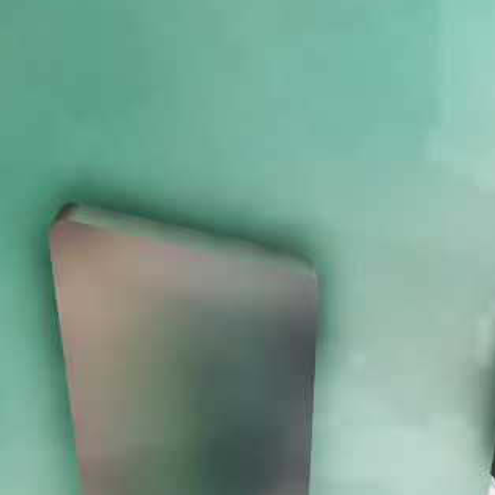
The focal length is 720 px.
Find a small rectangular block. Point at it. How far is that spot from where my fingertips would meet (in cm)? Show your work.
Where the fingertips would meet: pixel (198, 374), depth ≈ 10.6 cm
Small rectangular block: pixel (232, 489), depth ≈ 9.4 cm
Ahead = object depth − fingertip depth = 9.4 − 10.6 = -1.2 cm
Right of the fingertips ≈ 0.5 cm
Down from the fingertips ≈ 1.2 cm
Total distance = √(ahead² + right² + down²) = √((-1.2)² + 0.5² + 1.2²) = 1.8 cm
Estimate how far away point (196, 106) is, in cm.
7.9
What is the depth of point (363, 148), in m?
0.081
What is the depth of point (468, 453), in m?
0.098
